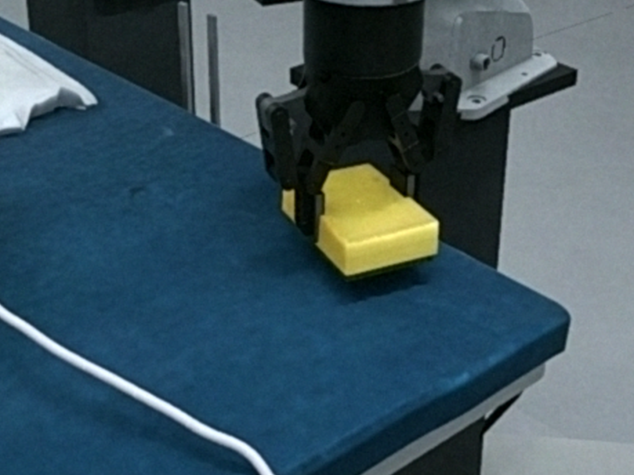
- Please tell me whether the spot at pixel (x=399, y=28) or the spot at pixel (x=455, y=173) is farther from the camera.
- The spot at pixel (x=455, y=173).
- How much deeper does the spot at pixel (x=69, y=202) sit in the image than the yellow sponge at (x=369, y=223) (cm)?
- 12.0 cm.
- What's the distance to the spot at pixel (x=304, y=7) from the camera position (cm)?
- 73.0 cm.
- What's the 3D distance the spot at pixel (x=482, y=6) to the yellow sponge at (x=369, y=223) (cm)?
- 32.2 cm.
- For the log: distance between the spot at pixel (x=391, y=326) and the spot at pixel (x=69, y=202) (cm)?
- 28.0 cm.
